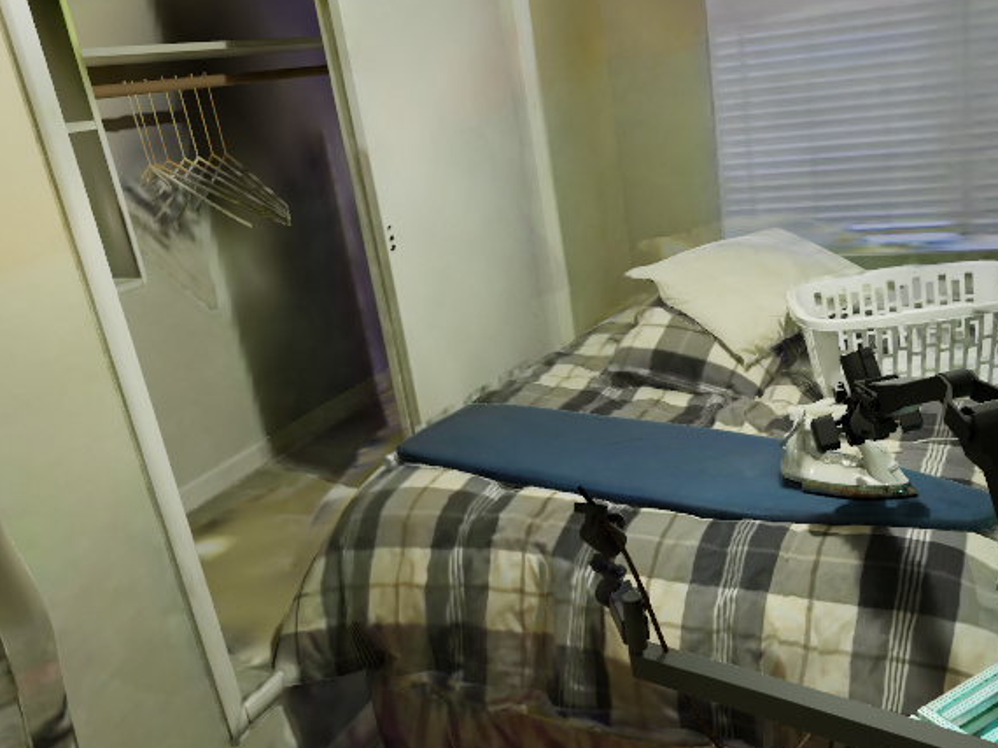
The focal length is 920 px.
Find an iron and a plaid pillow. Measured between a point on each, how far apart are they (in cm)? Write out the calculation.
Iron: at (813, 468), depth ≈ 176.3 cm
Plaid pillow: at (678, 354), depth ≈ 242.0 cm
Difference across the image ≈ 32.0 cm
Depth difference = 242.0 − 176.3 = 65.7 cm
Distance = √(difference across the image² + depth difference²) = √(32.0² + 65.7²) = 73.1 cm
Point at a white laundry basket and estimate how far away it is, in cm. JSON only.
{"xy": [820, 338], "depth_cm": 219.6}
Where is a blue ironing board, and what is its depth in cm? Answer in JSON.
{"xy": [524, 449], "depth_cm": 209.4}
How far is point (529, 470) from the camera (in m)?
1.986
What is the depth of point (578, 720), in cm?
174.3
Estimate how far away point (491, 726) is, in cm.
184.2
